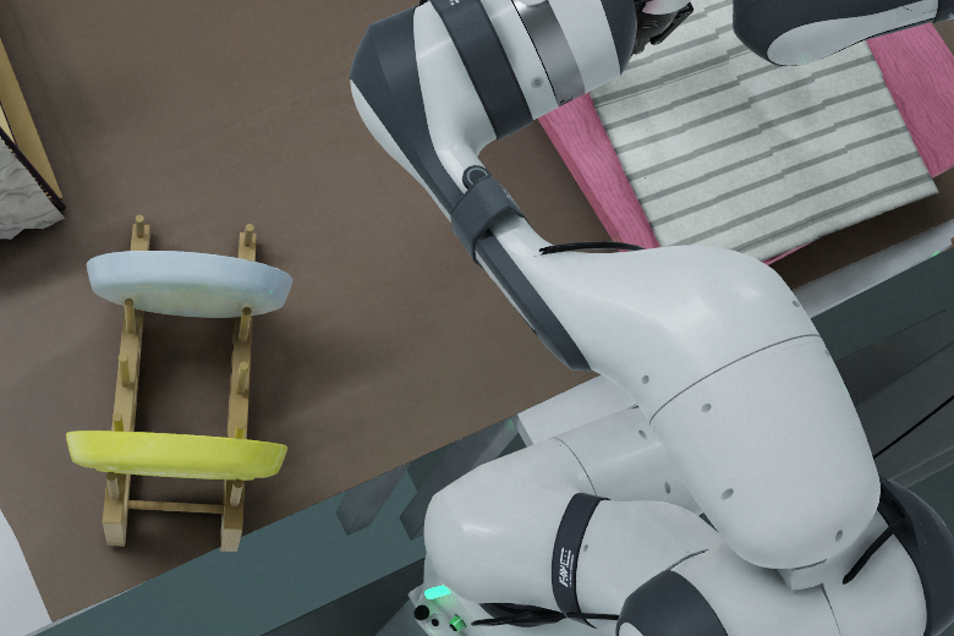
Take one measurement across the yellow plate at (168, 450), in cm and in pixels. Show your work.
Real size ≈ 17.1 cm
Opposite edges: (68, 449), (282, 461)
Size in the image = √((282 - 68)² + (461 - 449)²) = 214 px
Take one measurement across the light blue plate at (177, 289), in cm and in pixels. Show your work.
Real size ≈ 17.3 cm
Opposite edges: (89, 277), (289, 291)
Size in the image = √((289 - 89)² + (291 - 277)²) = 200 px
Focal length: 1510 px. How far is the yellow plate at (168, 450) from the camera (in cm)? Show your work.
Distance from the camera = focal length × real size / size in the image = 1510 × 17.1 / 214 = 120.7 cm
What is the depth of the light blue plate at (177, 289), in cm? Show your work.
Distance from the camera = focal length × real size / size in the image = 1510 × 17.3 / 200 = 130.6 cm
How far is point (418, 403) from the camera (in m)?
1.48
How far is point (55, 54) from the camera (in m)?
1.52
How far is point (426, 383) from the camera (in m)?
1.49
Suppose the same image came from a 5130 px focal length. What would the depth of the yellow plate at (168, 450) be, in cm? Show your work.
Distance from the camera = focal length × real size / size in the image = 5130 × 17.1 / 214 = 409.9 cm
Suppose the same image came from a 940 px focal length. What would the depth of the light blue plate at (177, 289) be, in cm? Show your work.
Distance from the camera = focal length × real size / size in the image = 940 × 17.3 / 200 = 81.3 cm
